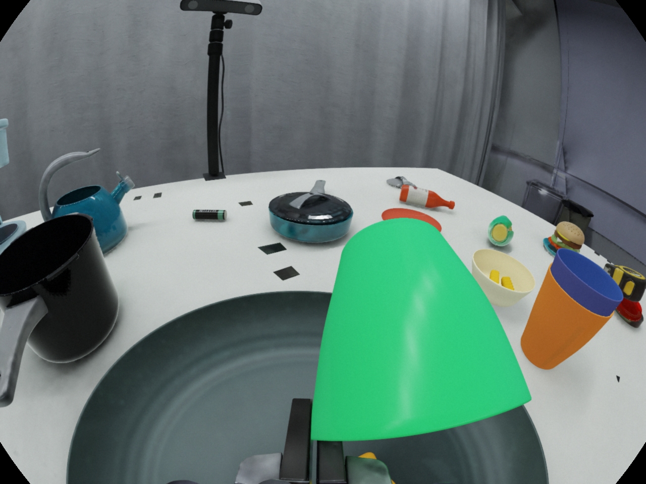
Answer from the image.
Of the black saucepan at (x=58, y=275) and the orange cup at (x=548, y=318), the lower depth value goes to the black saucepan.
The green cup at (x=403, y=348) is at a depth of 5.9 centimeters.
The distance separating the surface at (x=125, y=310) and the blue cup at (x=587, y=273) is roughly 43.2 centimeters.
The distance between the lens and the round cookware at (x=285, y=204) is 32.9 centimeters.
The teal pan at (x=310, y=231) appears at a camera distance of 30.4 centimeters.
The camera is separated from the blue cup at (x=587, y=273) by 15.6 centimeters.
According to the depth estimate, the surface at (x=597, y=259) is 36.8 centimeters from the camera.
